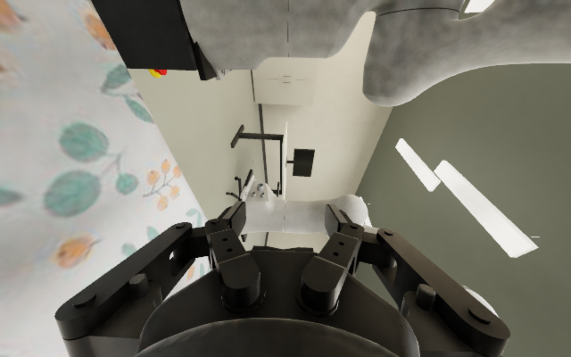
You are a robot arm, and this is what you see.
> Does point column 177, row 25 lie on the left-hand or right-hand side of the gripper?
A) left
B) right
A)
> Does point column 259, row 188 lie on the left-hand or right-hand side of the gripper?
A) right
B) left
B)
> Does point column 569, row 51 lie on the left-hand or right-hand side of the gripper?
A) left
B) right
B)
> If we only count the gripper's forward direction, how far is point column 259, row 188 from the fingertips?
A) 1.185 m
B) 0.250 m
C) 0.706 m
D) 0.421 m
D)
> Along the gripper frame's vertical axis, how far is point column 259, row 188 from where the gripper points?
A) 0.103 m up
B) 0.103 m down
B)
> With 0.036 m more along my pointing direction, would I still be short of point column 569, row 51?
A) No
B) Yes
B)
